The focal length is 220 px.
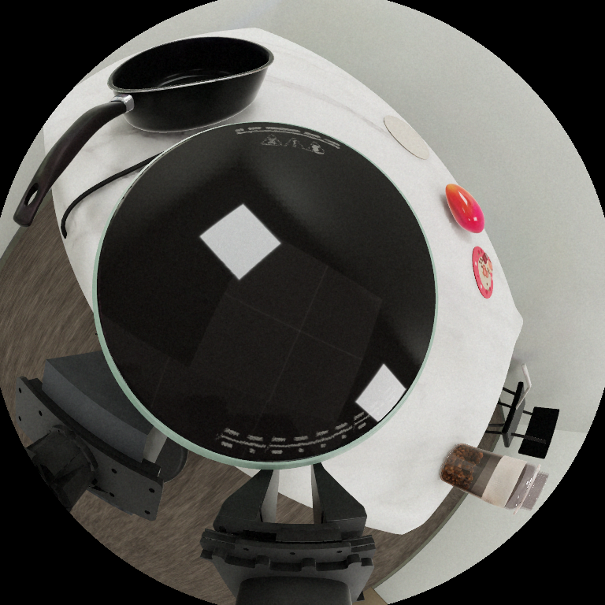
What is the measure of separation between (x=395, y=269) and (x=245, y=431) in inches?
5.74

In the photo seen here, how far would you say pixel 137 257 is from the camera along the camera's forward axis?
9.2 cm

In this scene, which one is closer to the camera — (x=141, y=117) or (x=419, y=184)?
(x=141, y=117)

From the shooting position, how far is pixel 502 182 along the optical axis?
24.74 inches

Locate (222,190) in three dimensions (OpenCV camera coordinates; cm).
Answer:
(-4.8, -6.8, 11.2)

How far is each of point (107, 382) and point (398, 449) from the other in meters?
0.367

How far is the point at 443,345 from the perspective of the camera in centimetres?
26.1

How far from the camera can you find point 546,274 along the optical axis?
2.224ft

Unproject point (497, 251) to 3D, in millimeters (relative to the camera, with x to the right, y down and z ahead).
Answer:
(1182, -308, 909)

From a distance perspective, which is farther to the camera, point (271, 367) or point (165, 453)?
point (165, 453)

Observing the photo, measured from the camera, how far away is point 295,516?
2.650ft

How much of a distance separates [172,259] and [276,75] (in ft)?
1.324

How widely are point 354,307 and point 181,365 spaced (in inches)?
4.14

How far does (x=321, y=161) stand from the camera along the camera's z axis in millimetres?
139

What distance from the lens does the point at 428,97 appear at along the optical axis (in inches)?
22.79

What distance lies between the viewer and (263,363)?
110mm

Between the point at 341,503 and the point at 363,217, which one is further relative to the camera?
the point at 363,217
